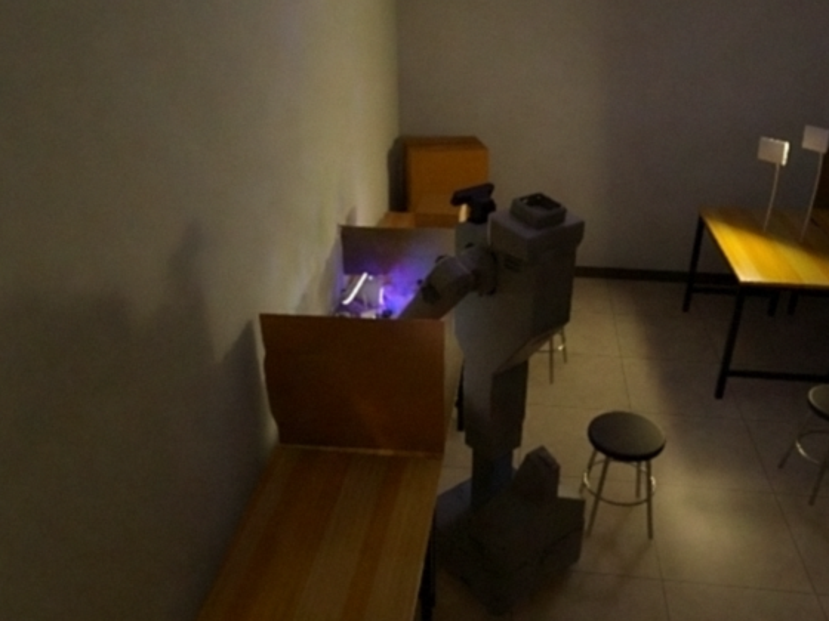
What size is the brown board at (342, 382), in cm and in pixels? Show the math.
True size ≈ 58.2 cm
Opposite edges: (265, 379), (443, 386)
Apparent size = √((443 - 265)² + (386 - 379)²) = 178 px
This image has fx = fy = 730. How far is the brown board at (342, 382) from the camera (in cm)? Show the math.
Depth = focal length × true size / apparent size = 730 × 58.2 / 178 = 238.7 cm
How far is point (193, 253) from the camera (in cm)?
178.4
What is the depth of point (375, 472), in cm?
234.9
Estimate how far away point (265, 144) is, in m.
2.294
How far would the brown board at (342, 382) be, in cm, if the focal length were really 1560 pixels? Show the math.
Depth = focal length × true size / apparent size = 1560 × 58.2 / 178 = 510.1 cm
